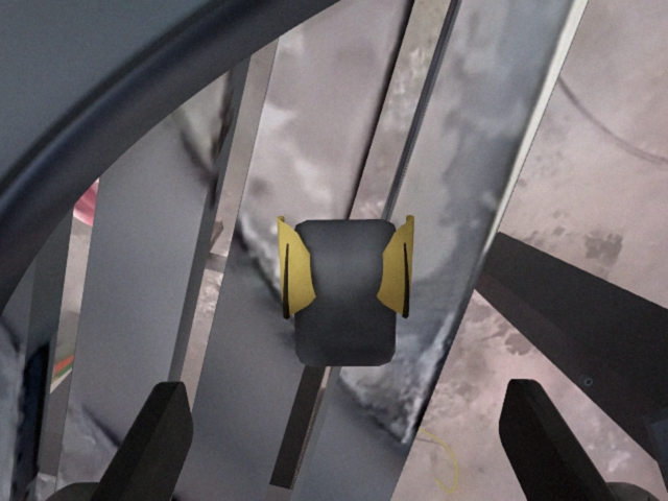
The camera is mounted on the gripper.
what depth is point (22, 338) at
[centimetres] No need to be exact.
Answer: Looks like 21 centimetres.
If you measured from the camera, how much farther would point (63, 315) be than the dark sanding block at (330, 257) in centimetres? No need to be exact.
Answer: About 99 centimetres further away.
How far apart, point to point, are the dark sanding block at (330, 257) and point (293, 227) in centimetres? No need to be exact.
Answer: Roughly 3 centimetres in a straight line.
